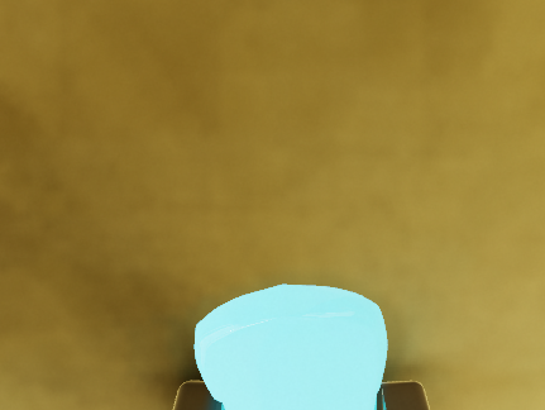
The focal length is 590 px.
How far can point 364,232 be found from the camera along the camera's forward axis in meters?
0.067

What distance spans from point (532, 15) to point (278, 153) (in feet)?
0.094

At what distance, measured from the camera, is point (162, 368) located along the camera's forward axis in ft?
0.282

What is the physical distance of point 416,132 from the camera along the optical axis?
5.8 centimetres

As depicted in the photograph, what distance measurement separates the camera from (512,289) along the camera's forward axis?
7.7 centimetres

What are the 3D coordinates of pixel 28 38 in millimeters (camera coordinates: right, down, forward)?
(-22, -15, 49)

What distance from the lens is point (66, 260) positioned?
69 millimetres

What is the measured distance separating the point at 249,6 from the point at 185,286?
38 mm

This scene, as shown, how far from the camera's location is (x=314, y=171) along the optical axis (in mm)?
61

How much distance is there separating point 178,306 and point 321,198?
2.6cm

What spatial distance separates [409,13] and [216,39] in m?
0.017

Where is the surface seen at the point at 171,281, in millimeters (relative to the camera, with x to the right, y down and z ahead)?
(-13, 10, 72)

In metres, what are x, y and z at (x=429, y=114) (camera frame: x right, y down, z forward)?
(0.016, -0.009, 0.056)

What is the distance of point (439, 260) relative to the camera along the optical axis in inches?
2.82

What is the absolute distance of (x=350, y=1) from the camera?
0.158ft

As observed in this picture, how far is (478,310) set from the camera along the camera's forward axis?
0.261ft
